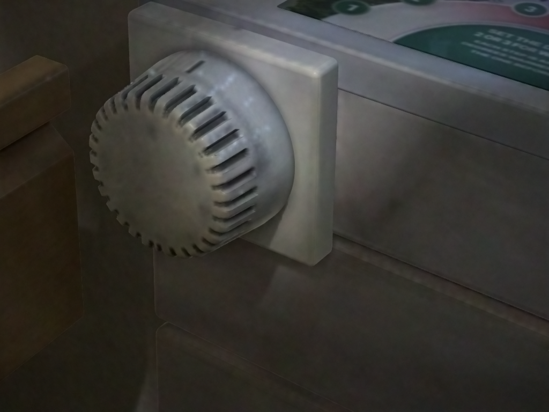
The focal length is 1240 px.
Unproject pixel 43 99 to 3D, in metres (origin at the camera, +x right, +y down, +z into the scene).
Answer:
(-0.100, -0.046, 0.536)

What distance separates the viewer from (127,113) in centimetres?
39.1

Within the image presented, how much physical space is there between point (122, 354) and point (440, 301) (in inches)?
14.91

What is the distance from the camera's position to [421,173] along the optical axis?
15.40 inches

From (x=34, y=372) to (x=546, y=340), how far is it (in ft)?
1.637

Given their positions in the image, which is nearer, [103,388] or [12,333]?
[12,333]

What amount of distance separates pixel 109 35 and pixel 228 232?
10.58 inches

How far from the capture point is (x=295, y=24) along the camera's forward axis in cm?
40.2

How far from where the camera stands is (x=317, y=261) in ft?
1.387

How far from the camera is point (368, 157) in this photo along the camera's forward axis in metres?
0.401

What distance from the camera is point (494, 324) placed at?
15.76 inches

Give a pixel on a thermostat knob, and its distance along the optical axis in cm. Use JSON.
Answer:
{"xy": [224, 161], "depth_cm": 38.1}

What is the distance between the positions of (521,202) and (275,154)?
0.258ft

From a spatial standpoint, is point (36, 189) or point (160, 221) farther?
point (36, 189)

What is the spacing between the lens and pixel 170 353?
0.508 meters

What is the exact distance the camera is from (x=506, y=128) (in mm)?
365

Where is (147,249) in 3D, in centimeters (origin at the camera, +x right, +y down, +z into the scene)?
(-7.1, 2.4, 69.6)

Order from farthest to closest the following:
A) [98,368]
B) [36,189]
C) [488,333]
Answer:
1. [98,368]
2. [36,189]
3. [488,333]
